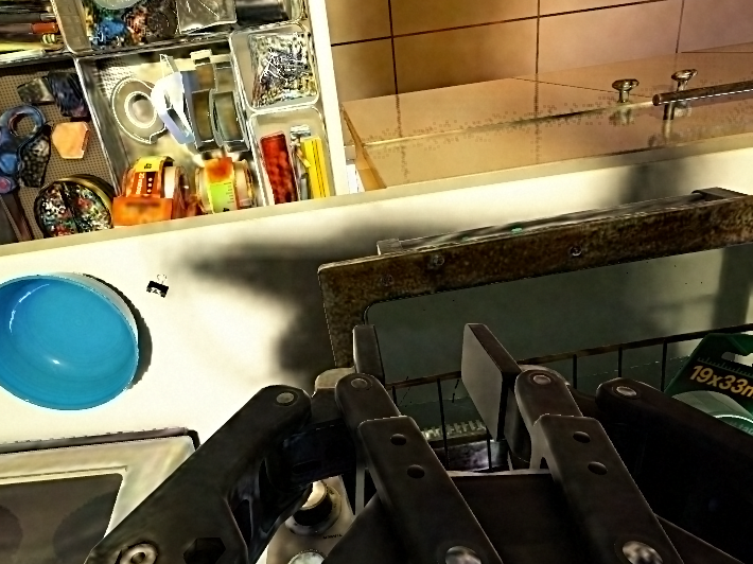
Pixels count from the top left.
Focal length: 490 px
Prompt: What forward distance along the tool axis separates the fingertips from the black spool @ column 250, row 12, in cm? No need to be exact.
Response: 36

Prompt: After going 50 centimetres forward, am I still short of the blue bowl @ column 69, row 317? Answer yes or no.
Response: No.

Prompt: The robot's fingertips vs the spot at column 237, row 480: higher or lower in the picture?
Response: Higher.

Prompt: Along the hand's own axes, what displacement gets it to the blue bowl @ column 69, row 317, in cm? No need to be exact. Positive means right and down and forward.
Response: (-24, 7, 22)

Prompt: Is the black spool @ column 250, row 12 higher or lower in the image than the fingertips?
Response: Higher.

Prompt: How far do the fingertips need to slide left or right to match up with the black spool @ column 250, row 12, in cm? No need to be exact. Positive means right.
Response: -10

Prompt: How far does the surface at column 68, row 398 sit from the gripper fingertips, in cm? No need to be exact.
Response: 34

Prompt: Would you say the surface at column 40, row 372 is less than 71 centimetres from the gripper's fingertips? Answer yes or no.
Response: Yes.

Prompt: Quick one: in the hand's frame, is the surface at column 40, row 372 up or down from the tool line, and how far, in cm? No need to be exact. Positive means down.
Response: 12

